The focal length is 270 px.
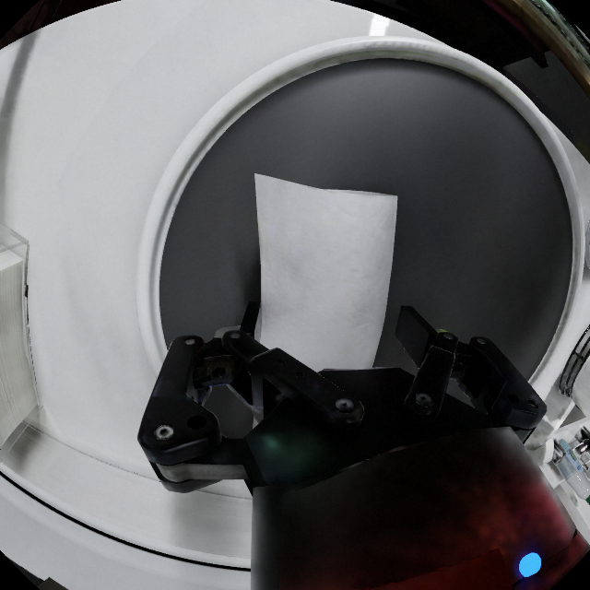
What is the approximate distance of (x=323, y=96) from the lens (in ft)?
0.448

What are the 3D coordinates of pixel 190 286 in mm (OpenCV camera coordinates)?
(-73, -6, 178)

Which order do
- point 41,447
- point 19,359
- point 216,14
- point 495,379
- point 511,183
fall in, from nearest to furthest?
point 495,379 < point 216,14 < point 511,183 < point 19,359 < point 41,447

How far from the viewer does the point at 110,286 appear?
19.4 centimetres

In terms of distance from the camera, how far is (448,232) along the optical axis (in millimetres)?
172

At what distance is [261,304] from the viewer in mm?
152

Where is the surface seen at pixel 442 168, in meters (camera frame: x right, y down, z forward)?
(0.103, -0.089, 0.155)

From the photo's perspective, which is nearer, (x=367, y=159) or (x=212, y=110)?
(x=212, y=110)

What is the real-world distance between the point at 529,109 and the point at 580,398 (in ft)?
1.405

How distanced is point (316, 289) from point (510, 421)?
10.5 cm

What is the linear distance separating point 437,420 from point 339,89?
0.183 m

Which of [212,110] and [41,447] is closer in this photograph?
[212,110]

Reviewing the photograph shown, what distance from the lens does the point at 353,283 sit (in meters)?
0.129

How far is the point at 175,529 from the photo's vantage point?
0.793 ft

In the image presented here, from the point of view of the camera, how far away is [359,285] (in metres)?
0.131

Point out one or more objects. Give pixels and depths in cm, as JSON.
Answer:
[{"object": "napkin box", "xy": [18, 258], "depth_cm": 16.1}]

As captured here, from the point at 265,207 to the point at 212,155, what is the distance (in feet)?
0.231

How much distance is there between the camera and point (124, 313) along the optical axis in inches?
8.04
